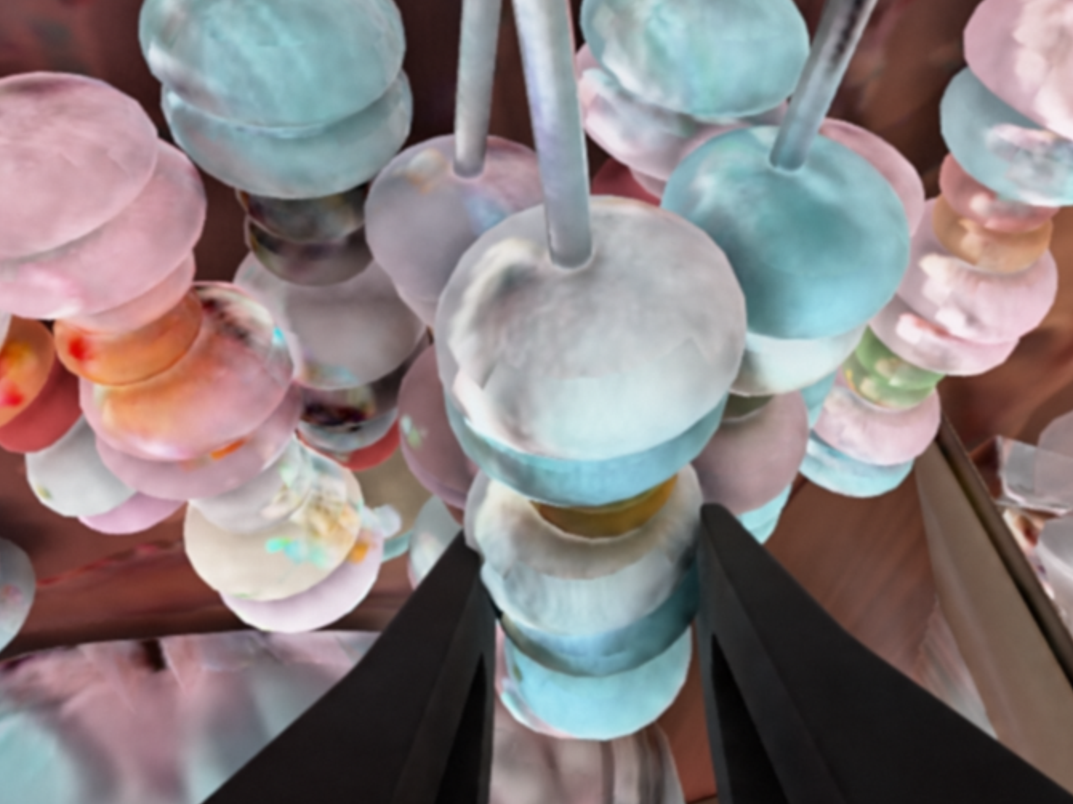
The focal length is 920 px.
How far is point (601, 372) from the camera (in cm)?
7.0
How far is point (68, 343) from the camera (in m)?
0.107
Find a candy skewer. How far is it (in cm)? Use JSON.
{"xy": [585, 428], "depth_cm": 7.1}
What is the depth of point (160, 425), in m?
0.109
